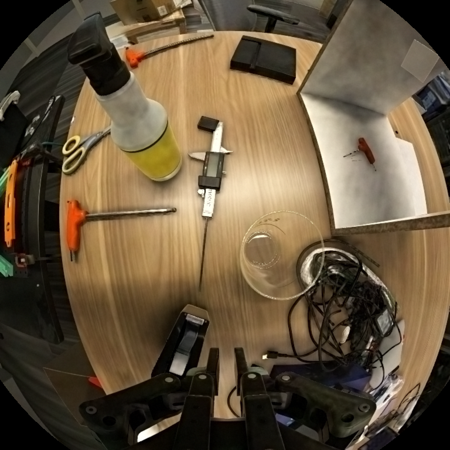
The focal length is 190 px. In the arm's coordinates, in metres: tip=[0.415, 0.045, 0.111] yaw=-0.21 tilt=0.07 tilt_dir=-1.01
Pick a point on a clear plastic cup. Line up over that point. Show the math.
Clear plastic cup: pixel (286, 273)
Where the gripper would land: (221, 298)
Gap right in the image ≈ 0.085 m
Gap up in the image ≈ 0.049 m
Image right, in the arm's axes = (cos(yaw), sin(yaw)) = (cos(-0.21), sin(-0.21)) = (0.978, -0.208)
Image up, in the arm's axes = (-sin(yaw), cos(yaw)) = (0.208, 0.978)
Move = gap right × image right + gap up × image up = 0.085 × (0.978, -0.208) + 0.049 × (0.208, 0.978) = (0.093, 0.030) m
Target = tip + move = (0.415, 0.045) + (0.093, 0.030) = (0.508, 0.075) m
Distance to move = √(0.093² + 0.030²) = 0.098 m
Lined up before the move (within 0.02 m)? 0.098 ≥ 0.02, so no
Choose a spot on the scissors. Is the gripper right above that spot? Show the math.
Scissors: pixel (93, 139)
Where the gripper would land: (221, 298)
Gap right in the image ≈ -0.256 m
Gap up in the image ≈ 0.285 m
Image right, in the arm's axes = (cos(yaw), sin(yaw)) = (cos(-0.21), sin(-0.21)) = (0.978, -0.208)
Image up, in the arm's axes = (-sin(yaw), cos(yaw)) = (0.208, 0.978)
Move = gap right × image right + gap up × image up = -0.256 × (0.978, -0.208) + 0.285 × (0.208, 0.978) = (-0.191, 0.332) m
Target = tip + move = (0.415, 0.045) + (-0.191, 0.332) = (0.224, 0.377) m
Distance to move = √((-0.191)² + 0.332²) = 0.383 m
Lined up (within 0.02 m)? 0.383 ≥ 0.02, so no
